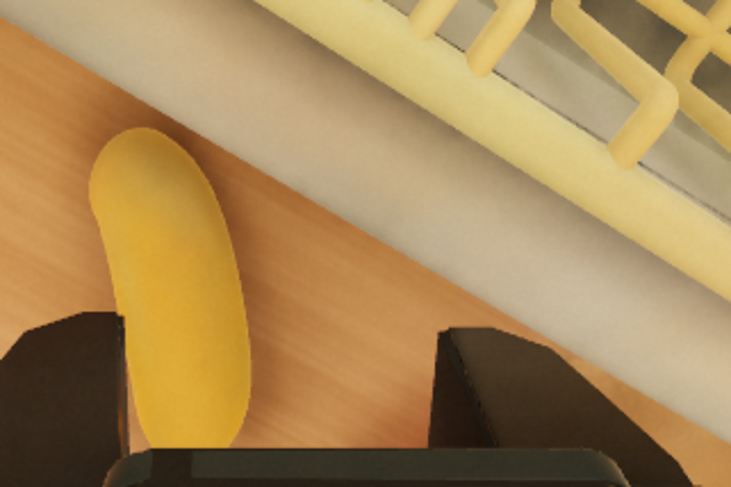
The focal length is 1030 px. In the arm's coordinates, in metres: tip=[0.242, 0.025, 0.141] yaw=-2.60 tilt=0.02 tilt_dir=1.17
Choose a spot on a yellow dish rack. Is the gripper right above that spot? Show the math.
Yellow dish rack: pixel (474, 105)
Where the gripper would land: (260, 130)
Offset right in the image: about 0.023 m
Offset up in the image: about 0.033 m
Image right, in the arm's axes = (cos(yaw), sin(yaw)) = (cos(-2.60), sin(-2.60)) = (-0.857, -0.516)
Image up, in the arm's axes = (-sin(yaw), cos(yaw)) = (0.516, -0.857)
Move = offset right * image right + offset up * image up = 0.023 * (-0.857, -0.516) + 0.033 * (0.516, -0.857) = (-0.003, -0.040) m
Target = tip + move = (0.242, 0.025) + (-0.003, -0.040) = (0.239, -0.015) m
Length of the move = sqrt((-0.003)^2 + (-0.040)^2) = 0.040 m
Lined up (within 0.02 m)? 0.040 >= 0.02, so no
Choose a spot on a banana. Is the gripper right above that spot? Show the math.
Banana: pixel (162, 281)
Where the gripper would land: (260, 130)
Offset right in the image: about -0.019 m
Offset up in the image: about -0.022 m
Image right, in the arm's axes = (cos(yaw), sin(yaw)) = (cos(-2.60), sin(-2.60)) = (-0.857, -0.516)
Image up, in the arm's axes = (-sin(yaw), cos(yaw)) = (0.516, -0.857)
Move = offset right * image right + offset up * image up = -0.019 * (-0.857, -0.516) + (-0.022) * (0.516, -0.857) = (0.005, 0.029) m
Target = tip + move = (0.242, 0.025) + (0.005, 0.029) = (0.247, 0.054) m
Length of the move = sqrt(0.005^2 + 0.029^2) = 0.029 m
Lined up (within 0.02 m)? 0.029 >= 0.02, so no
